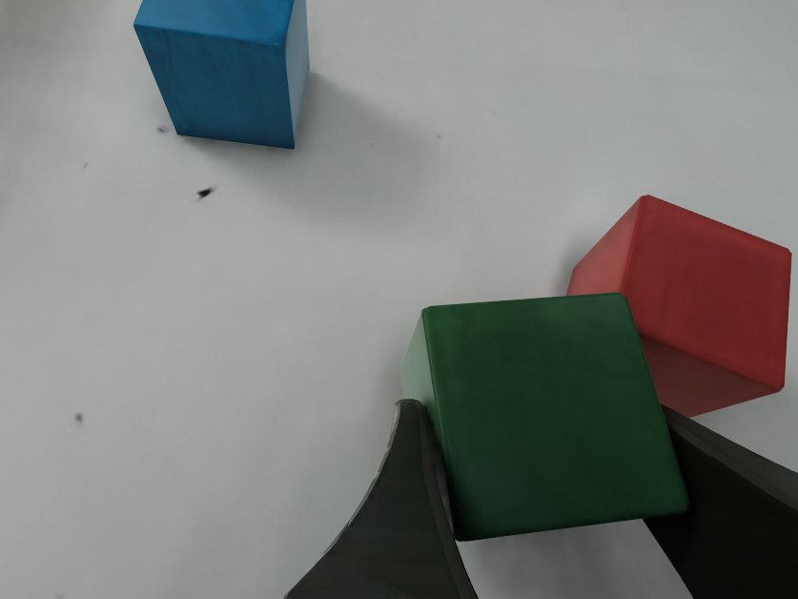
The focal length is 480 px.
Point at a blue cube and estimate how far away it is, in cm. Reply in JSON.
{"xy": [194, 16], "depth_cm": 16.1}
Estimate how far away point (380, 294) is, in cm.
18.4
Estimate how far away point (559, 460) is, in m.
0.098
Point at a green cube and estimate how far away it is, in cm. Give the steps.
Position in the image: (540, 373)
Edges: (527, 298), (557, 529)
Size in the image = sqrt((557 - 527)^2 + (529 - 298)^2) = 233 px
Actual size: about 4.9 cm
Depth = focal length * actual size / size in the image = 480 * 4.9 / 233 = 10.1 cm
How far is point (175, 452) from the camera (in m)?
0.155
